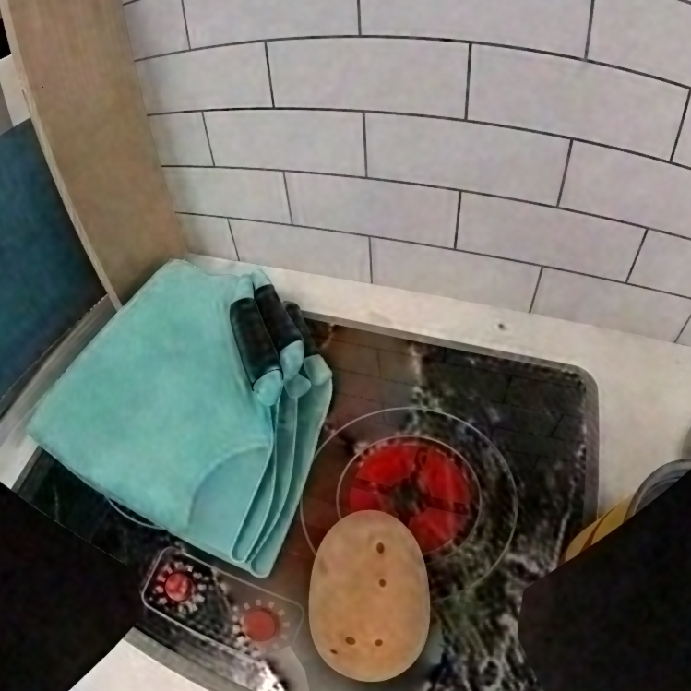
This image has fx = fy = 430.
Operator: in gripper frame, up/down to the turquoise folded cloth @ <221, 354>? No need to be exact.
Robot: Roughly 4 cm up.
Operator: In this image, how far are the gripper's fingertips from the brown potato @ <367, 606>? No need to be exact.
Robot: About 5 cm straight-line.
Operator: Follow the gripper's pointing line: does it get within 3 cm of pixel <336, 363>? Yes or no?
Robot: No.
Operator: Tell me the along-axis distance from the gripper's tips to the turquoise folded cloth @ <221, 354>. No need to be exact.
Robot: About 13 cm.
Operator: In the wrist camera, up or down from the end effector centerline, how far is pixel <397, 114>? No need to be exact.
Robot: Should be 16 cm up.
